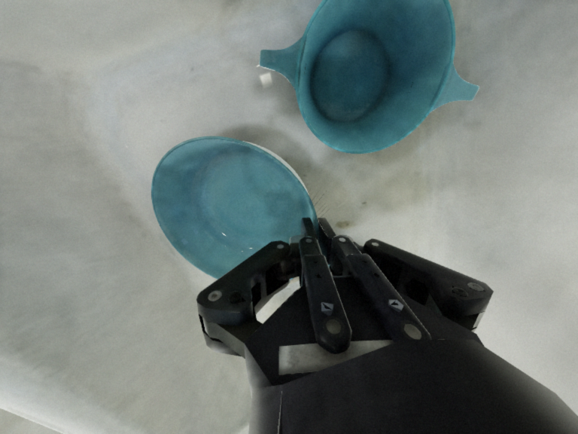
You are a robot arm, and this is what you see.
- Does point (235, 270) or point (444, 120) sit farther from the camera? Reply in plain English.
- Checking point (235, 270) against point (444, 120), the farther from the camera turns out to be point (444, 120).
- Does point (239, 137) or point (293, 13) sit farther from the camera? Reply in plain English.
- Checking point (239, 137) against point (293, 13), the farther from the camera turns out to be point (239, 137).
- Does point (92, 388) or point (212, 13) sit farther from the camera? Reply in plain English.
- Checking point (92, 388) against point (212, 13), the farther from the camera turns out to be point (92, 388).
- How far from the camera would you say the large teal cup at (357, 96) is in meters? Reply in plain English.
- As far as I can tell, the large teal cup at (357, 96) is 0.188 m from the camera.
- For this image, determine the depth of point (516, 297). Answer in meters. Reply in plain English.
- In this image, the depth of point (516, 297) is roughly 0.167 m.
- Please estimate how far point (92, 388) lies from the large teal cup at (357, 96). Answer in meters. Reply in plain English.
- Straight-line distance, point (92, 388) to the large teal cup at (357, 96): 0.338 m.
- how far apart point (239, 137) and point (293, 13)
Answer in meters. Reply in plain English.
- A straight line from point (239, 137) to point (293, 13) would be 0.108 m long.
